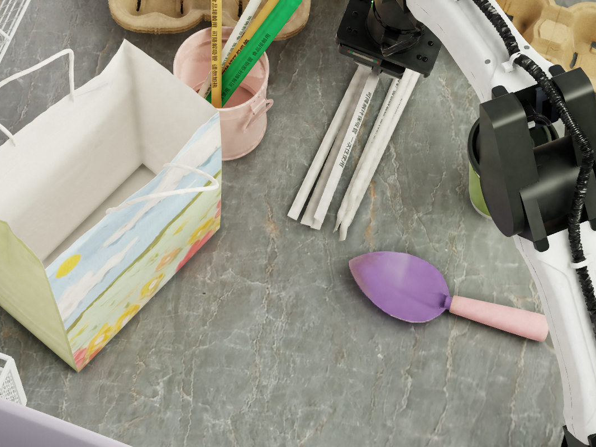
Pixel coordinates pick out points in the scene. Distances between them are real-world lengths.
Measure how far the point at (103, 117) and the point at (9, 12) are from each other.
0.14 m

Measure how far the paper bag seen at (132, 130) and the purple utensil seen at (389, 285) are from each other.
0.30 m

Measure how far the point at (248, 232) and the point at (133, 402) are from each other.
0.21 m

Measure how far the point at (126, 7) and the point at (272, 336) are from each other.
0.39 m

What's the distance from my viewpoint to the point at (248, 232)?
1.58 m

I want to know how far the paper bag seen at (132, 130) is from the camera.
1.51 m

